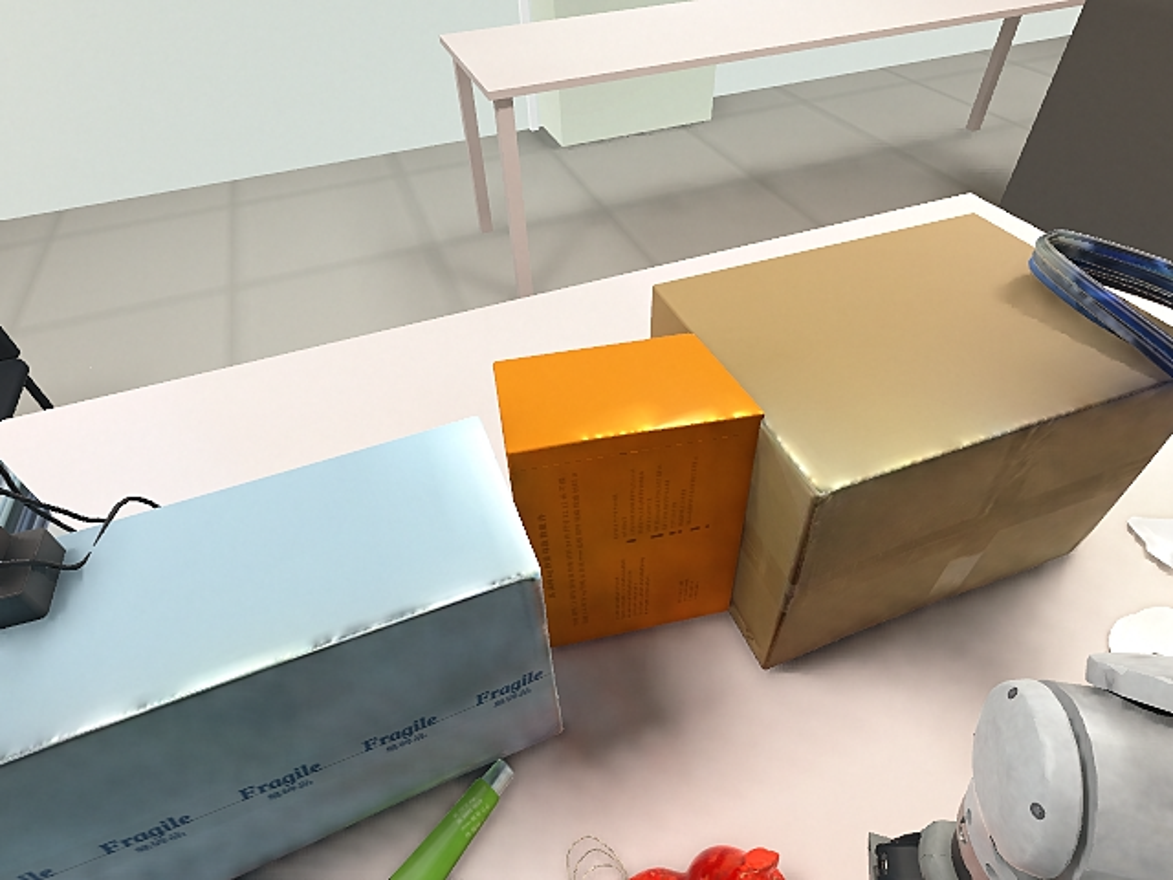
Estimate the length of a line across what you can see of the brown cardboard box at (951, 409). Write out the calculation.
Real span: about 35.3 cm
Edge pixels: (753, 465), (1143, 355)
Span in the image = sqrt((1143 - 753)^2 + (465 - 355)^2) = 405 px
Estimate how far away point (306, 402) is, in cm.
97.6
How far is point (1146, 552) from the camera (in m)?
0.742
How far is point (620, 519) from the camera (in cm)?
56.7
